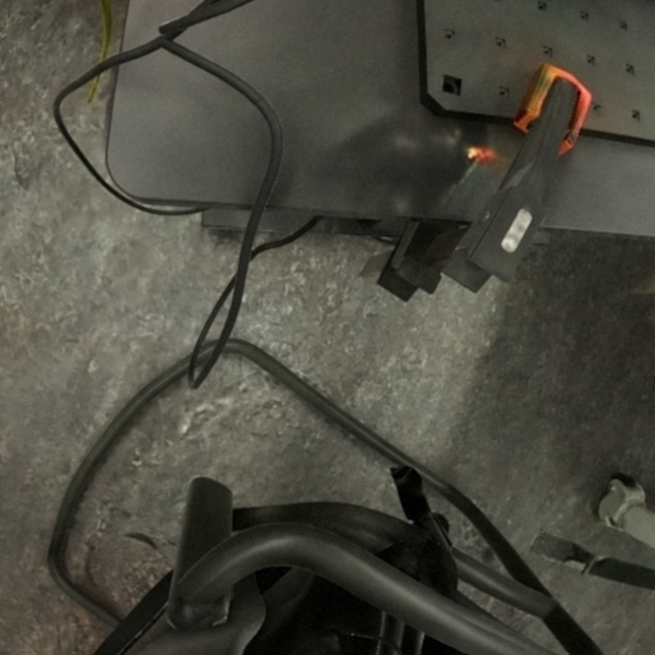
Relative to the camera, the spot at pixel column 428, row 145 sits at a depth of 238 mm.
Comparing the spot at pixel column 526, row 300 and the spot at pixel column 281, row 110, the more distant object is the spot at pixel column 526, row 300.
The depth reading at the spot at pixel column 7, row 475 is 923 mm.
